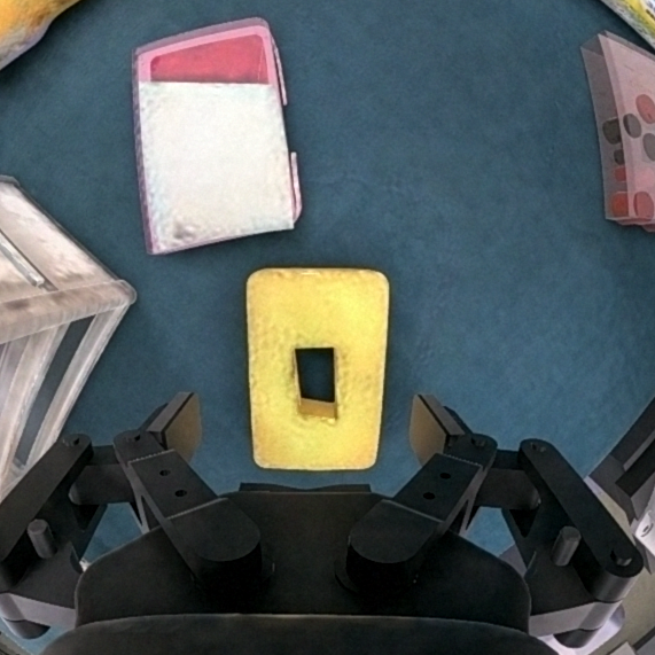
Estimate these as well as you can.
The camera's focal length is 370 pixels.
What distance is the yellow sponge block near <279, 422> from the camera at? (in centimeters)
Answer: 19.4 centimeters
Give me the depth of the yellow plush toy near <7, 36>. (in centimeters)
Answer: 11.8 centimeters
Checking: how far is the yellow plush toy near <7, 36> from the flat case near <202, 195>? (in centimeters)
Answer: 18.6 centimeters
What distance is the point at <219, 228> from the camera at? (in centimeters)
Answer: 17.5 centimeters
